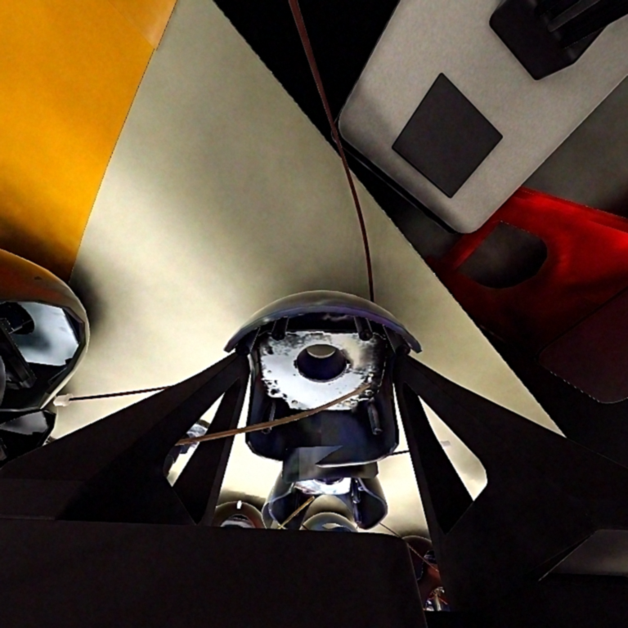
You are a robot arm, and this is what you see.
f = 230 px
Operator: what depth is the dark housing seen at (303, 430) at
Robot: 11.9 cm
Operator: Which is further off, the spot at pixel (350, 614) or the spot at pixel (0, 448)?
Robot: the spot at pixel (0, 448)
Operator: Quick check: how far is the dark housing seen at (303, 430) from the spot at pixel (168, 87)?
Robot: 15.6 cm
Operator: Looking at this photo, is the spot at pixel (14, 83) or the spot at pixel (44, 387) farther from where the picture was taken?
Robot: the spot at pixel (44, 387)
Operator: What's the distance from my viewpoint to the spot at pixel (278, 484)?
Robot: 15.9 cm
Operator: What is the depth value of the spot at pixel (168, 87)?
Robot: 8.5 cm
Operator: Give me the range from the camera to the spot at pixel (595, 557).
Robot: 3.9 cm
